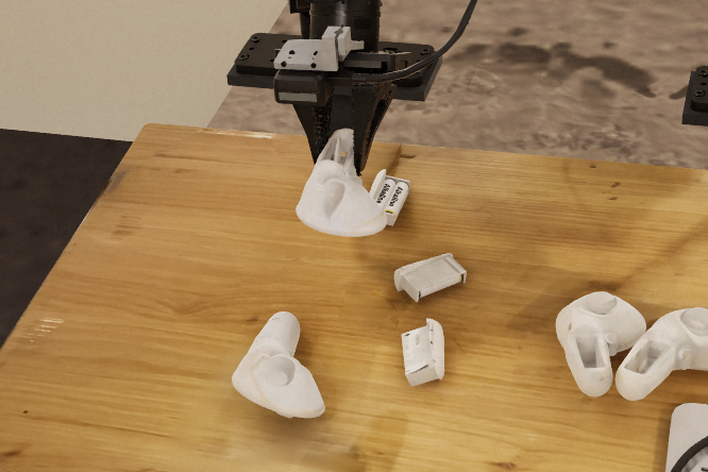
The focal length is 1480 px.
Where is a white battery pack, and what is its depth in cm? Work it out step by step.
Position in the image: (416, 286)
Edge pixels: (396, 289), (459, 264)
Size in the image = sqrt((459 - 396)^2 + (289 - 264)^2) = 68 px
Physical size: about 5.6 cm
Depth = focal length * physical size / size in the image = 1480 * 5.6 / 68 = 121.9 cm
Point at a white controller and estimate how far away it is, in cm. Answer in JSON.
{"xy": [341, 214], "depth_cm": 116.2}
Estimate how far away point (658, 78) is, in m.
1.851
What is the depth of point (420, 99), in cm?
147.8
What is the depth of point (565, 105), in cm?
181.6
